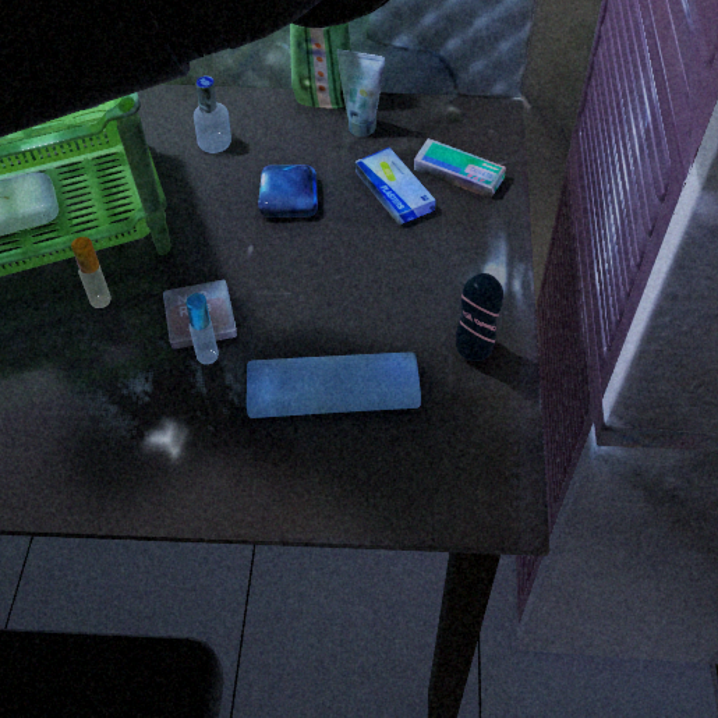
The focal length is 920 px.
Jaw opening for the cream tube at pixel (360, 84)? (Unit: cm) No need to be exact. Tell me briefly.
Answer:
Just about 5 cm.
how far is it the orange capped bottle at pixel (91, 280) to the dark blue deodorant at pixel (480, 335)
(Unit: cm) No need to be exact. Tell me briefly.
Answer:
~39 cm
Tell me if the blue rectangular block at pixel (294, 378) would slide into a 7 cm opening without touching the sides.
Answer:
Yes
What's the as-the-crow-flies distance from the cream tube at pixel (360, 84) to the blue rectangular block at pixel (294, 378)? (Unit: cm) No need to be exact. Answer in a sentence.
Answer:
The distance is about 38 cm.
